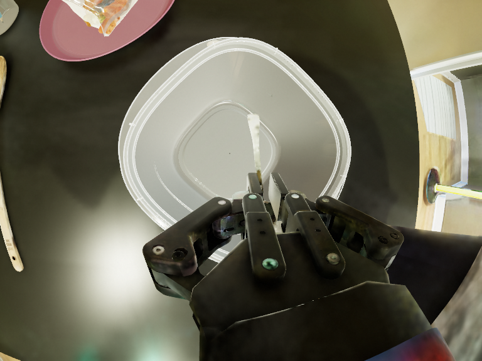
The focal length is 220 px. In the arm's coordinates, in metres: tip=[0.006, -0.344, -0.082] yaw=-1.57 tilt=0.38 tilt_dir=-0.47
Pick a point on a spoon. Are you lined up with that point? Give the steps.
Spoon: at (253, 127)
Where the gripper would land: (257, 182)
Gap right in the picture ≈ 0.007 m
Gap up in the picture ≈ 0.053 m
Picture right, in the arm's axes = (cos(yaw), sin(yaw)) = (cos(-1.57), sin(-1.57)) = (0.001, -1.000)
Picture up, in the arm's axes = (-sin(yaw), cos(yaw)) = (1.000, 0.001)
Move = gap right * picture right + gap up * picture up = 0.007 * (0.001, -1.000) + 0.053 * (1.000, 0.001) = (0.053, -0.007) m
New position = tip + move = (0.006, -0.344) + (0.053, -0.007) = (0.059, -0.351) m
Distance to move = sqrt(0.053^2 + (-0.007)^2) = 0.053 m
Lined up (within 0.02 m)? 0.053 >= 0.02, so no
